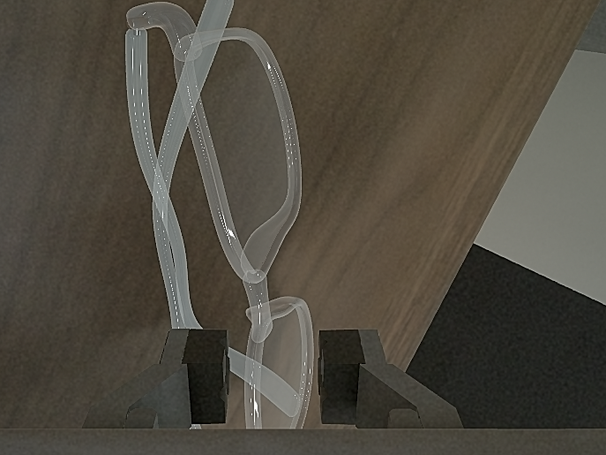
> 3.7 inches — is the glasses at (211, 79) closer than that to the camera?
A. Yes B. No
B. No
> How much farther off is the surface at (372, 155) than the surface at (372, 397)?
A. 2.5 inches B. 4.3 inches
A. 2.5 inches
> Could you estimate how far the surface at (430, 299) is from the camera?
A. 9.6 inches B. 4.5 inches
A. 9.6 inches
